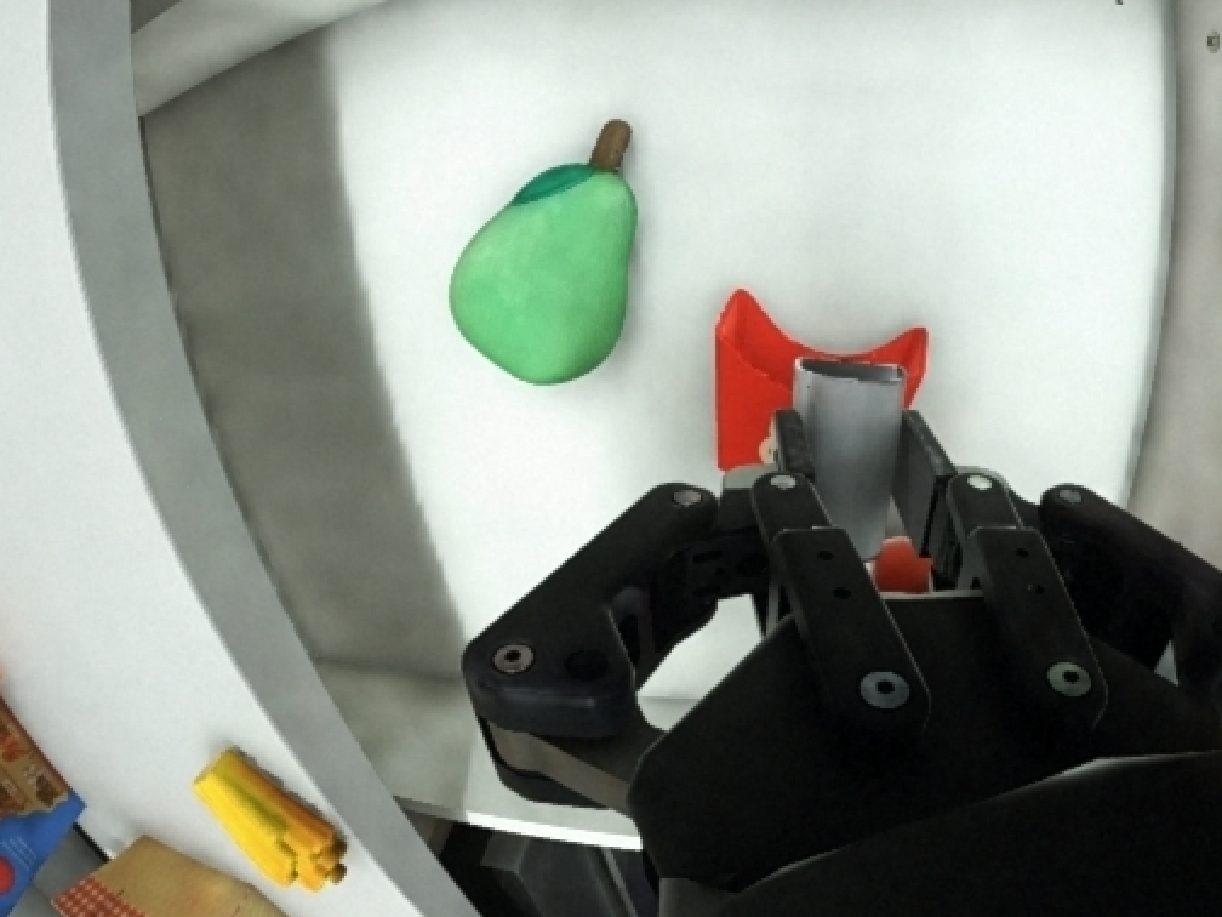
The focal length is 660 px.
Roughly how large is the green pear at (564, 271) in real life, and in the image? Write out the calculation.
True span ≈ 7.3 cm
Endpoints: (482, 355), (634, 202)
Span in pixels = √((634 − 482)² + (355 − 202)²) = 216 px
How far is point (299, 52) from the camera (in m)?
0.213
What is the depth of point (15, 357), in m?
0.113
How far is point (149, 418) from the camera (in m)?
0.125
